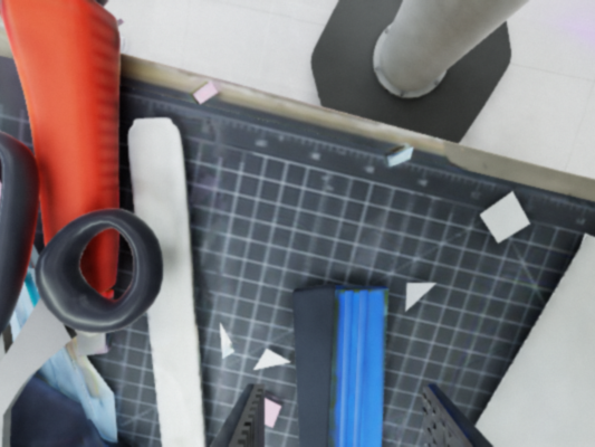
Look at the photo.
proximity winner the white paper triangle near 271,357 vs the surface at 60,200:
surface at 60,200
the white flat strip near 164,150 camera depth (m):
0.135
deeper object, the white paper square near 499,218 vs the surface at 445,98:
surface at 445,98
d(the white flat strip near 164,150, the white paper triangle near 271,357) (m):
0.110
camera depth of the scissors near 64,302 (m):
0.122
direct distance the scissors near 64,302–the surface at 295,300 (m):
0.092
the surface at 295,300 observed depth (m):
0.141
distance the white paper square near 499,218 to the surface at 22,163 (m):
0.193
